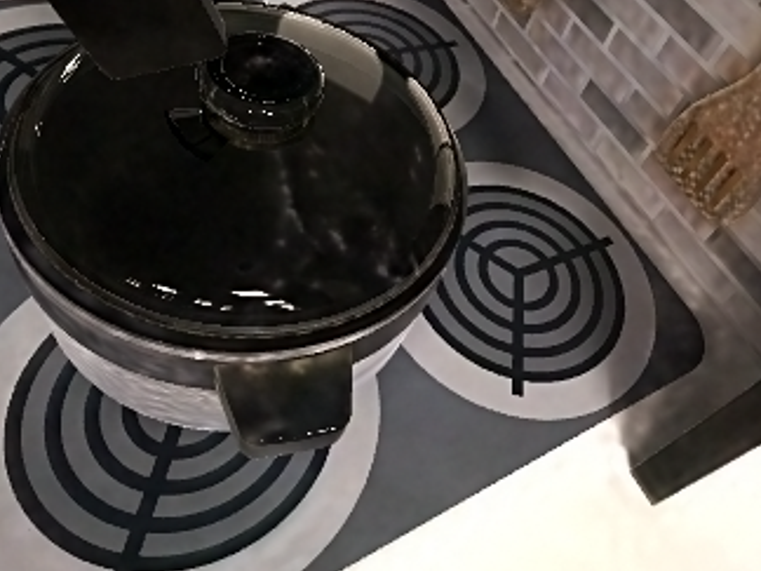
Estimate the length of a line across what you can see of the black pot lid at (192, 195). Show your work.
True size ≈ 11.1 cm
Edge pixels: (16, 246), (448, 122)
Apparent size = √((448 - 16)² + (246 - 122)²) = 449 px
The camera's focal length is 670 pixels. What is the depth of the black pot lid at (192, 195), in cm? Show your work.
Distance = focal length · true size / apparent size = 670 · 11.1 / 449 = 16.6 cm
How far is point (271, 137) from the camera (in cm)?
16.6
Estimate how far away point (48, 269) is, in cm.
14.7
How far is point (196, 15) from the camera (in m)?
0.11
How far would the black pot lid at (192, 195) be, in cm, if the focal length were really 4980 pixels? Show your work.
Distance = focal length · true size / apparent size = 4980 · 11.1 / 449 = 123.1 cm
